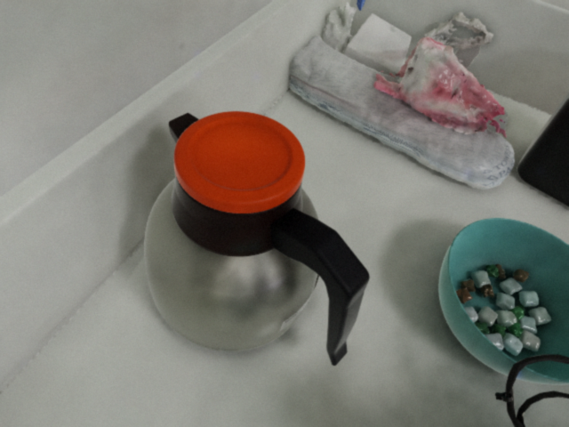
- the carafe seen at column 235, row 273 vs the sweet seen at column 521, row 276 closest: The carafe.
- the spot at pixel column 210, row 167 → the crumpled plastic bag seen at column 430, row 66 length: 373 millimeters.
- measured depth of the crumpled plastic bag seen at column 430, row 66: 492 millimeters.
